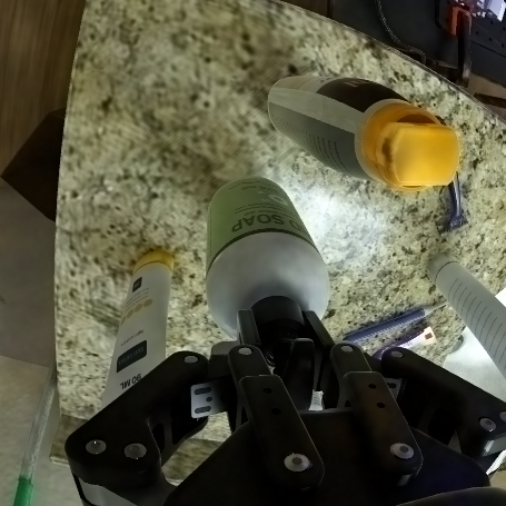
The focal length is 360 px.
- wrist cam says up or down from the tool axis for the soap pump bottle near (270, 241)?
- up
- In gripper-forward terms, how far away is the soap pump bottle near (270, 241) from the tips (centimetres)?
- 1.1 centimeters
